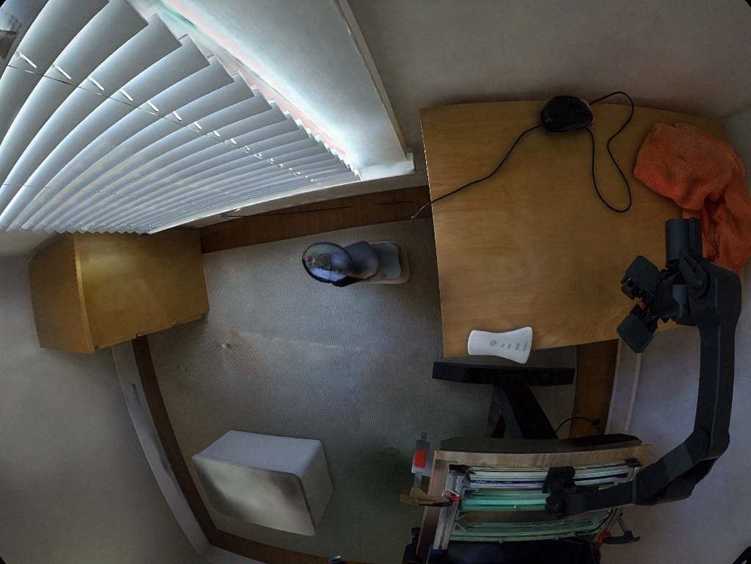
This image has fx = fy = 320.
The actual length of the household appliance is close to 392 mm.
The household appliance appears at a camera distance of 1175 mm.
